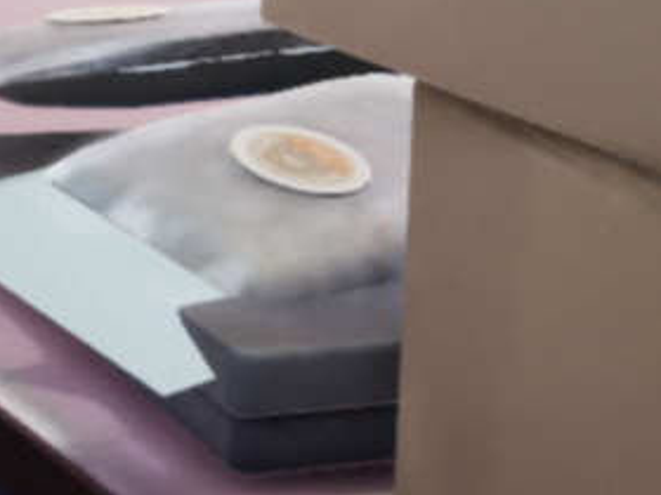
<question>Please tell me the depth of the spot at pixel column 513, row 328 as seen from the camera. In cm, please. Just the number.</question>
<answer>48.1</answer>
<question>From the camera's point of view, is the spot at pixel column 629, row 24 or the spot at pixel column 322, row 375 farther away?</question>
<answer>spot at pixel column 322, row 375</answer>
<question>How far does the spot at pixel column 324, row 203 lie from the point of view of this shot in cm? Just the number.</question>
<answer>62.8</answer>
